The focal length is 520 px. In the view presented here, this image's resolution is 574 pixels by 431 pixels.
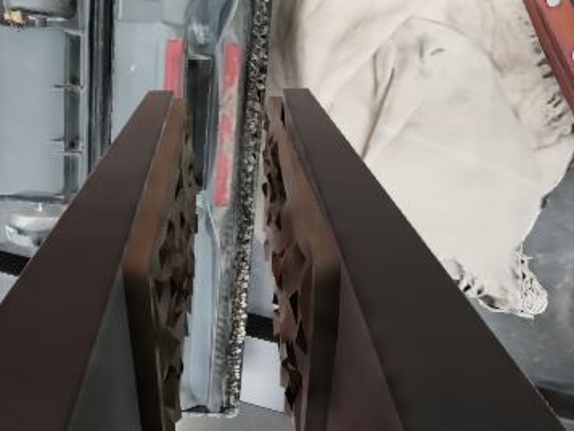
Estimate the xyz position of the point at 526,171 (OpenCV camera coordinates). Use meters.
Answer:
(0.102, -0.020, 0.241)

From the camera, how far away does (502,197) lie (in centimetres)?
23.7

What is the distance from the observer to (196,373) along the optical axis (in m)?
0.24

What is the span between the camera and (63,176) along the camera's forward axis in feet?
0.65

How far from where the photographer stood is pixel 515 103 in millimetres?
232

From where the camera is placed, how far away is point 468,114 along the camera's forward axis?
22.3cm

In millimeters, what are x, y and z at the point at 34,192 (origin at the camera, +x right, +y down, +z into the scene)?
(-102, -9, 199)

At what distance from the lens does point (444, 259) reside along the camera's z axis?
0.26 metres

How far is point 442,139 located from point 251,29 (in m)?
0.09

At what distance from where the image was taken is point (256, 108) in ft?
0.67

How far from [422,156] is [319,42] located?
6.3 cm

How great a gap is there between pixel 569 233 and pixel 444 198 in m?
0.07

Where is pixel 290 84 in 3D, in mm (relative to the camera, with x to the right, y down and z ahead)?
(1, -60, 238)

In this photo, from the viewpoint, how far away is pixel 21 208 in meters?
0.21

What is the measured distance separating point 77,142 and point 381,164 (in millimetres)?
125

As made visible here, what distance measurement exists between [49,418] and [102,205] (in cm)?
2.3

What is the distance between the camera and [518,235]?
10.07 inches

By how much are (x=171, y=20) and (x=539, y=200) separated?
0.18 meters
